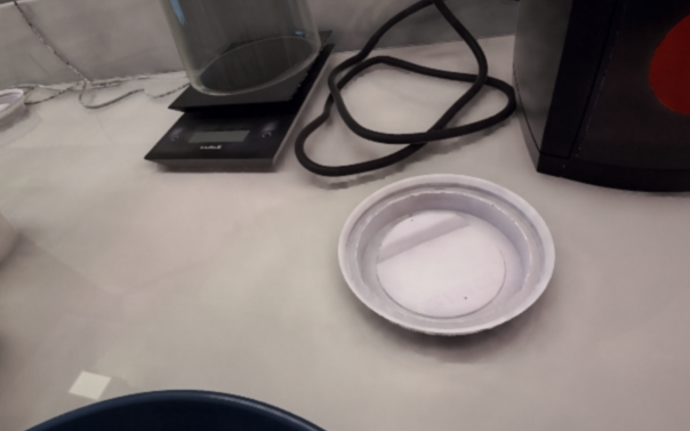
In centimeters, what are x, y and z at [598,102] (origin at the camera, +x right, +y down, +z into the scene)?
(11.4, -5.1, 17.9)

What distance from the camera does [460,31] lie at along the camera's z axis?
305 mm

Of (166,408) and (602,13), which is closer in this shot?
(166,408)

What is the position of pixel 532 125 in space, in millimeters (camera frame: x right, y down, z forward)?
(105, -51, 221)

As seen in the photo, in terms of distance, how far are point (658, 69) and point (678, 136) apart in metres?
0.035

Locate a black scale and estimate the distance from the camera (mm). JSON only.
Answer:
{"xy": [261, 137], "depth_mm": 278}

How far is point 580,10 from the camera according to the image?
16.2 cm

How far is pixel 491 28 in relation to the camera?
356mm

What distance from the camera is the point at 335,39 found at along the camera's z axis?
15.35 inches

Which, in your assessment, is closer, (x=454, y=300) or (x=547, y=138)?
(x=454, y=300)

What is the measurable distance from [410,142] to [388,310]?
0.118 m

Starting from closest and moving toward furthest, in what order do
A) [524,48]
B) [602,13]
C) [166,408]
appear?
[166,408] → [602,13] → [524,48]

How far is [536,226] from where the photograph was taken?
178 mm

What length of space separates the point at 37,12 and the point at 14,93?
0.113 m

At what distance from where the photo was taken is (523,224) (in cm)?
18.7

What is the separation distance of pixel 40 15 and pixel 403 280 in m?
0.543

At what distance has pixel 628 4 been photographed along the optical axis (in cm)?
15.2

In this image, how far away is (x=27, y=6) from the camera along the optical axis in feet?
1.411
